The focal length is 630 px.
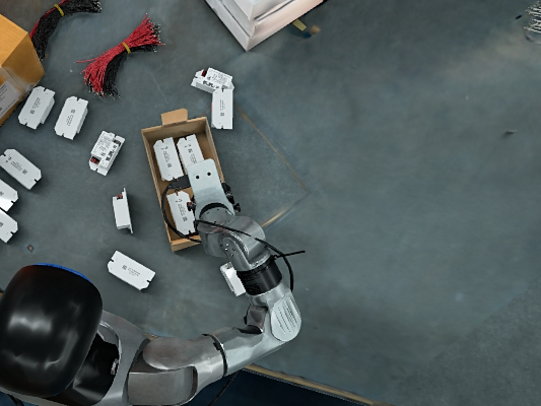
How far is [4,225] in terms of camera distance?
1124 millimetres

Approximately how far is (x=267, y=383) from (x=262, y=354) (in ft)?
3.379

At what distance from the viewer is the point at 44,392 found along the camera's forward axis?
0.658 metres

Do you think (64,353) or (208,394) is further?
(208,394)

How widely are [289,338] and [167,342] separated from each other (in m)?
0.190

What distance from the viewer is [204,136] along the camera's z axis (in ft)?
4.098

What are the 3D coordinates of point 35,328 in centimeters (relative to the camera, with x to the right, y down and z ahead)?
(-24.4, 13.0, 64.2)

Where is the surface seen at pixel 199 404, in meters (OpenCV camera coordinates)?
(-0.212, 0.600, 1.864)

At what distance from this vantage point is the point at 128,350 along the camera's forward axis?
2.760 feet

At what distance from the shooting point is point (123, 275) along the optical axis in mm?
1138

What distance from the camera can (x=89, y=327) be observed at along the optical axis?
0.684 metres

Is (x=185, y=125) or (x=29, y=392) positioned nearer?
(x=29, y=392)

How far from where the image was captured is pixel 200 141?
1245 millimetres

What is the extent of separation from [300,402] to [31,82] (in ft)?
4.045

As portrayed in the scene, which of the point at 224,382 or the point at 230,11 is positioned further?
the point at 224,382

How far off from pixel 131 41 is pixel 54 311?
745 mm

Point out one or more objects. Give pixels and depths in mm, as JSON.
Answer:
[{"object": "white carton", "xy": [260, 20], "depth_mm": 1211}]

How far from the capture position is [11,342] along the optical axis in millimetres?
637
